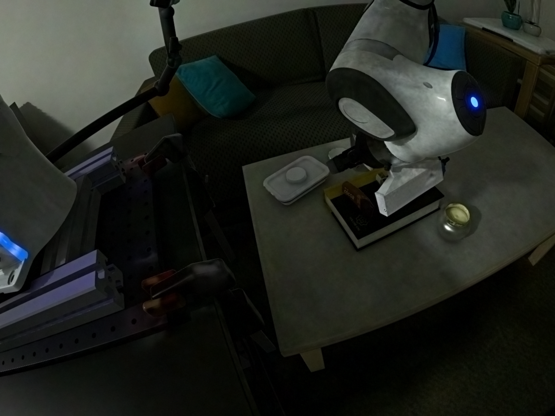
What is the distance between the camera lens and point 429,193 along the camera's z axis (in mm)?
566

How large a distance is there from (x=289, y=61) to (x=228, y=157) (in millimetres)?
616

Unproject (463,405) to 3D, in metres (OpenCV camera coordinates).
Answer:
(0.596, 0.634, 0.580)

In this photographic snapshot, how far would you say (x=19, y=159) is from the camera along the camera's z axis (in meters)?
0.181

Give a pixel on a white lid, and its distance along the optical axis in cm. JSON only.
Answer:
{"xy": [303, 175], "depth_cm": 68.6}

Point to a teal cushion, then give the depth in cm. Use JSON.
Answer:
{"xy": [215, 79], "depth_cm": 96.5}

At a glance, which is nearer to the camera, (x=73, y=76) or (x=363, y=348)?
(x=363, y=348)

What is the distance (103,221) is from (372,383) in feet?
2.823

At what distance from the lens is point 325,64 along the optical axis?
122.7 cm

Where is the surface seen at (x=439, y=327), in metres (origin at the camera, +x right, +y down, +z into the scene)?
(0.561, 0.416, 0.782)

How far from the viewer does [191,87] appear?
0.916 meters

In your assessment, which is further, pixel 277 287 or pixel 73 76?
pixel 73 76

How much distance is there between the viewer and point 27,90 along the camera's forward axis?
1.077 m

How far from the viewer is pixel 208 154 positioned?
93.4 cm

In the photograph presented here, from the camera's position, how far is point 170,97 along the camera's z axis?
1011 mm

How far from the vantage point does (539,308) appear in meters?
0.684

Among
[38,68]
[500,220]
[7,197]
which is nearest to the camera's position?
[7,197]

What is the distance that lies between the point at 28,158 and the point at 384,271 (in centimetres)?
59.5

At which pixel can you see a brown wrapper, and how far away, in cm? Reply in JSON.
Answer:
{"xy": [368, 214], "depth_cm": 54.3}

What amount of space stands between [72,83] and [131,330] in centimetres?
165.9
